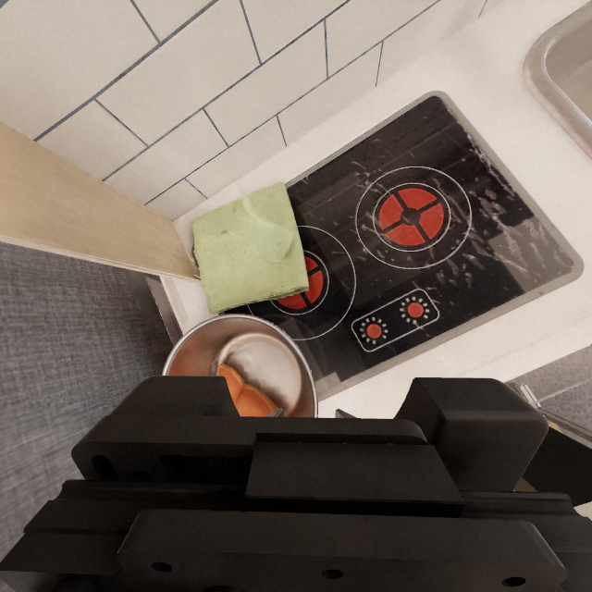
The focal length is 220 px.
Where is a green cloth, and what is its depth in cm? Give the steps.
Position in the image: (267, 266)
Endpoints: (197, 261), (299, 235)
Size in the image = sqrt((299 - 197)^2 + (261 - 235)^2) = 105 px
True size: about 10.5 cm
Depth = focal length * true size / size in the image = 220 * 10.5 / 105 = 22.0 cm
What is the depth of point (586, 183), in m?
0.168
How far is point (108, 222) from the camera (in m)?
0.152
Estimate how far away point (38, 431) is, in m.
0.160
